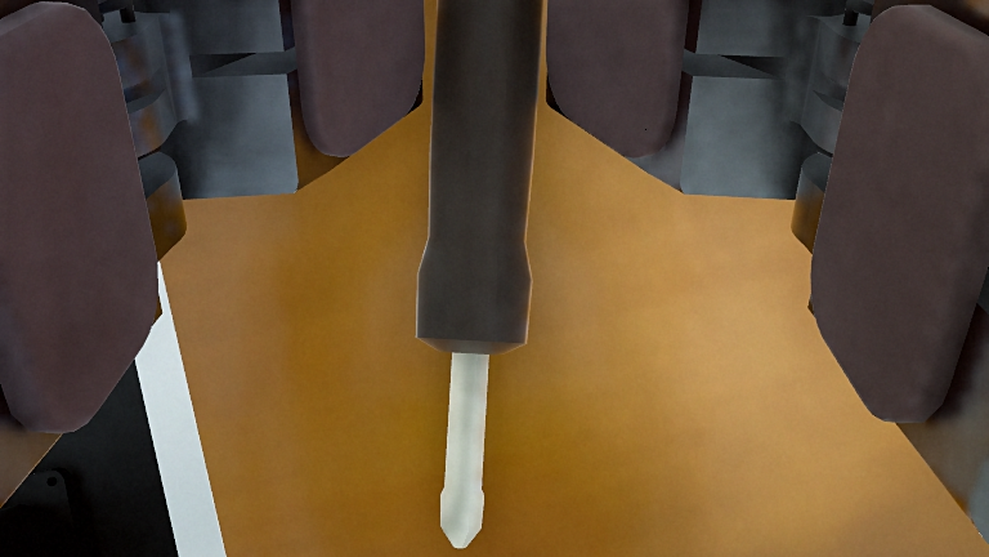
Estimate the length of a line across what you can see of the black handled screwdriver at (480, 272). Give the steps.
Physical size ≈ 1.8 cm
Endpoints: (418, 269), (531, 275)
Apparent size = √((531 − 418)² + (275 − 269)²) = 113 px
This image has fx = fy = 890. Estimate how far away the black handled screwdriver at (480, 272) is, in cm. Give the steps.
Depth = focal length × physical size / apparent size = 890 × 1.8 / 113 = 14.2 cm
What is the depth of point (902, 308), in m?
0.065
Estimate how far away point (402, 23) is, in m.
0.123
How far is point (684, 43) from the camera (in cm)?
10.4
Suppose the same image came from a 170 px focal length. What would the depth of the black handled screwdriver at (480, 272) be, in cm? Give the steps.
Depth = focal length × physical size / apparent size = 170 × 1.8 / 113 = 2.7 cm
